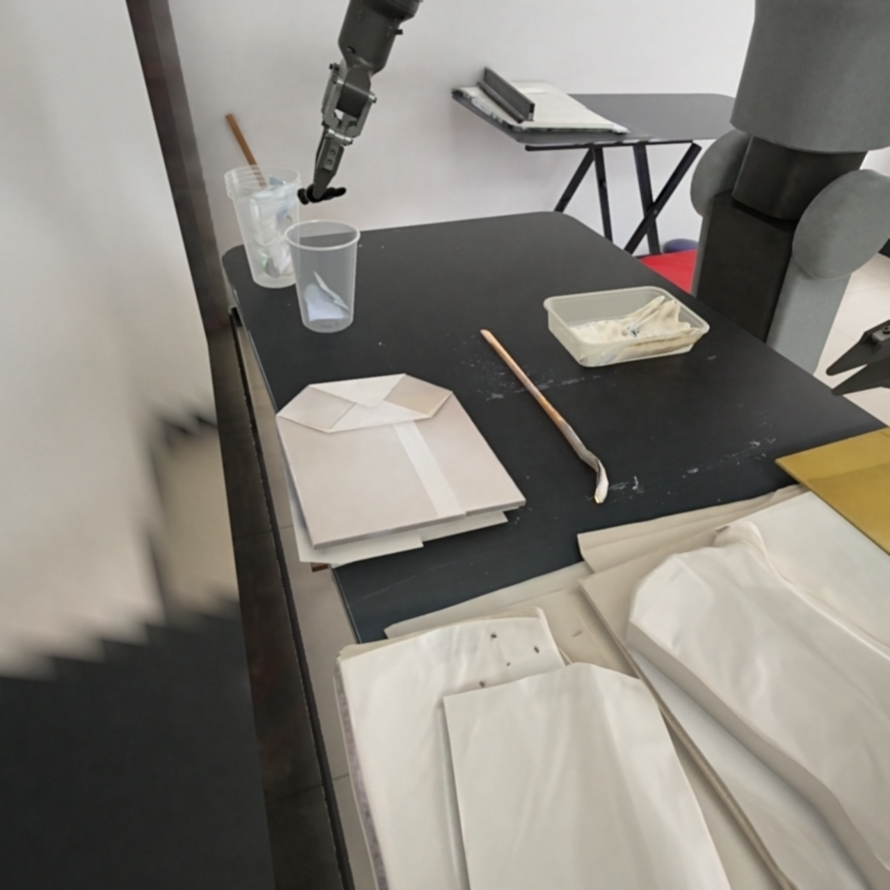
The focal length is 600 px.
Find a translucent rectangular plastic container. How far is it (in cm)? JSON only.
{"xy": [595, 314], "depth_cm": 78.0}
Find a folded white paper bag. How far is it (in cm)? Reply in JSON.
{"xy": [414, 478], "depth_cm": 50.3}
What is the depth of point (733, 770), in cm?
35.0
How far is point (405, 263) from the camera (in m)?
0.890
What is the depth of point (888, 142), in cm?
78.7
